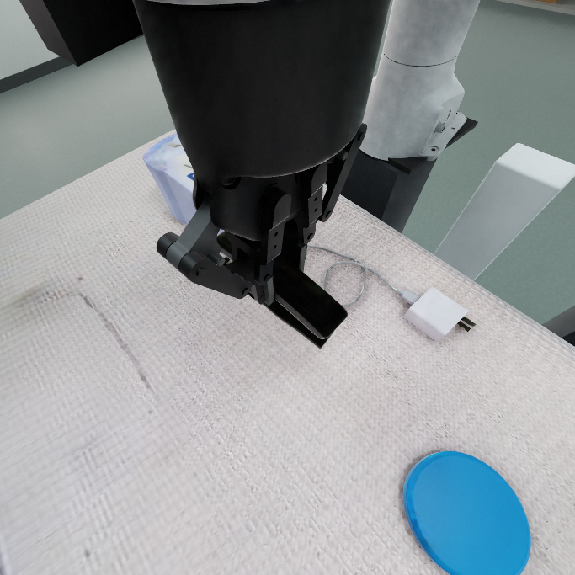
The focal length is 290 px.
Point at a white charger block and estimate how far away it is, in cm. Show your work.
Position in the image: (433, 310)
Edges: (427, 335), (454, 301)
Size in pixels = √((454 - 427)² + (335 - 301)²) = 43 px
Real size ≈ 5.3 cm
Depth = focal length · real size / size in pixels = 290 · 5.3 / 43 = 35.7 cm
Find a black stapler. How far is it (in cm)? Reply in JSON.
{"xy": [301, 305], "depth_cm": 20.8}
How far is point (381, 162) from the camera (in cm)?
55.2
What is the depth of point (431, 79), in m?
0.444
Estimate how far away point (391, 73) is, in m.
0.457
